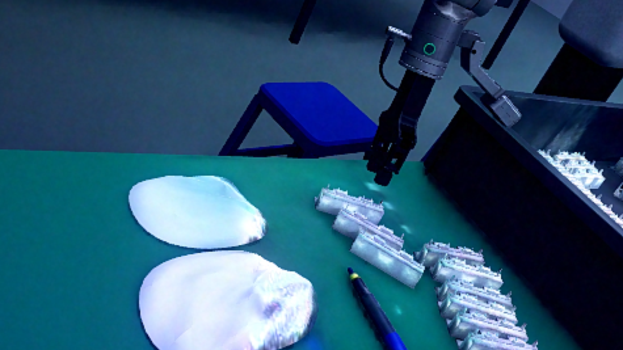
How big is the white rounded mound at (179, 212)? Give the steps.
Actual size ≈ 15.7 cm
Edge pixels: (132, 212), (262, 212)
Size in the image = 262 - 132 = 130 px
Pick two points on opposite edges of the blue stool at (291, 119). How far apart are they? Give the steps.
Actual size ≈ 37.4 cm
Edge pixels: (240, 118), (372, 121)
Size in the image = √((372 - 240)² + (121 - 118)²) = 132 px
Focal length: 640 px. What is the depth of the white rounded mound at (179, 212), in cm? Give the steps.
Depth = focal length · actual size / size in the image = 640 · 15.7 / 130 = 77.3 cm
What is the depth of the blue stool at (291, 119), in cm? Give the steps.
Depth = focal length · actual size / size in the image = 640 · 37.4 / 132 = 181.3 cm
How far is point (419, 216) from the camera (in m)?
0.913
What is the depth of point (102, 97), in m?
2.260
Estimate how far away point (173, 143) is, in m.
2.179
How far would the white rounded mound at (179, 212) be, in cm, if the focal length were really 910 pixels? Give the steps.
Depth = focal length · actual size / size in the image = 910 · 15.7 / 130 = 109.9 cm
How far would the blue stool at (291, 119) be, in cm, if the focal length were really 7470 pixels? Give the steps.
Depth = focal length · actual size / size in the image = 7470 · 37.4 / 132 = 2116.5 cm
